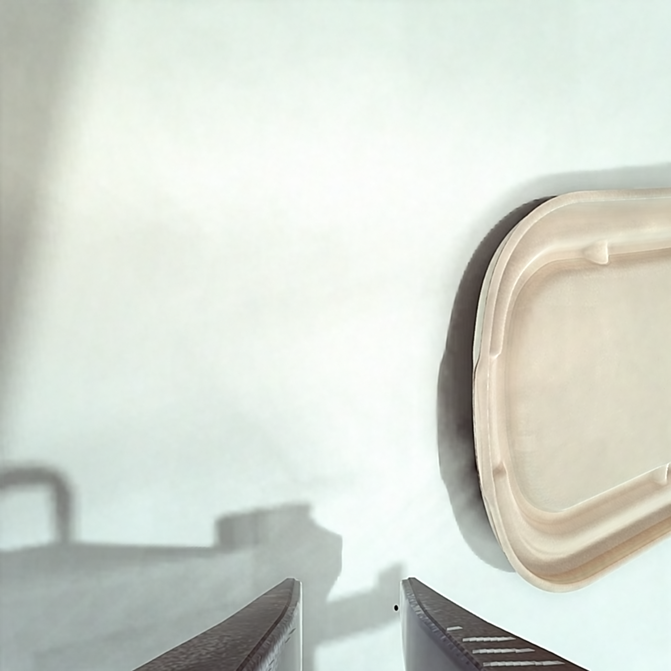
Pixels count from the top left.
far object pixel (x=661, y=409) vs pixel (x=82, y=215)	pixel (x=661, y=409)
far object pixel (x=50, y=275) vs pixel (x=349, y=188)	pixel (x=349, y=188)
camera-to-pixel (x=118, y=287) distance	5.4 inches
measured distance pixel (x=118, y=287) to pixel (x=154, y=547)	2.4 inches
depth to pixel (x=206, y=215)	5.6 inches
pixel (x=154, y=547) range from camera	5.9 inches
distance from pixel (x=82, y=215) to pixel (x=349, y=188)	2.5 inches
